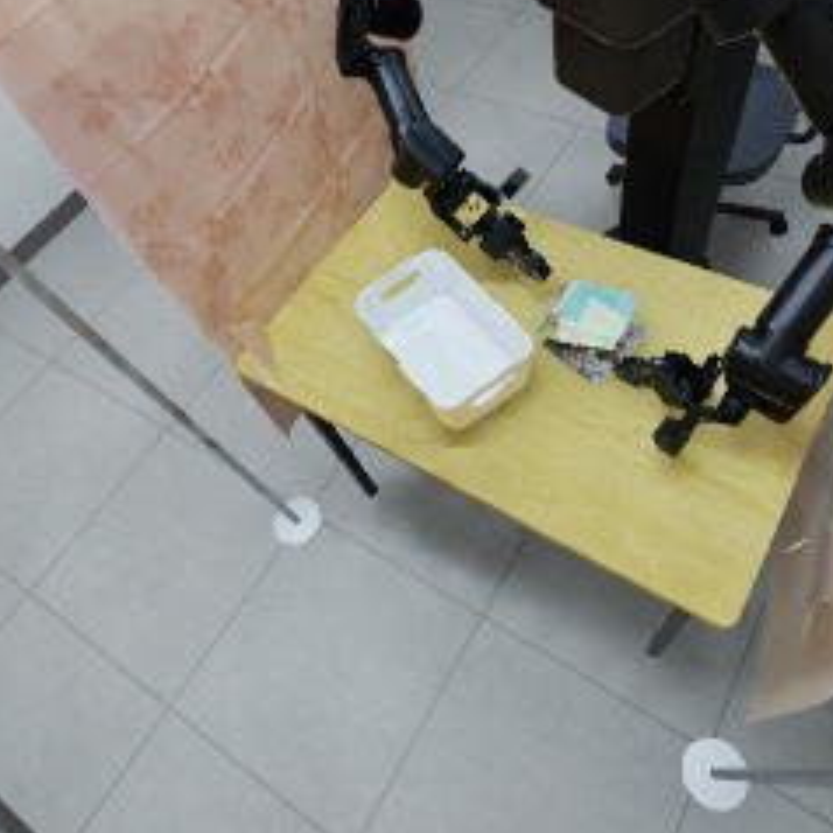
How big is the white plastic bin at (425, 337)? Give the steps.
Physical span ≈ 32.3 cm
Edge pixels: (385, 276), (506, 398)
Span in the image = √((506 − 385)² + (398 − 276)²) = 172 px
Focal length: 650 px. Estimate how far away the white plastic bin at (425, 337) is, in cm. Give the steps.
Distance = focal length × physical span / span in the image = 650 × 32.3 / 172 = 122.1 cm
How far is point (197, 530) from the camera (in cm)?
194.3
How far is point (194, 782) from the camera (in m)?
1.608
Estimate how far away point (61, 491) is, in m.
2.076
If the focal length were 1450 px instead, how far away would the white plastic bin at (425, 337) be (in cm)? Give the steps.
Distance = focal length × physical span / span in the image = 1450 × 32.3 / 172 = 272.3 cm
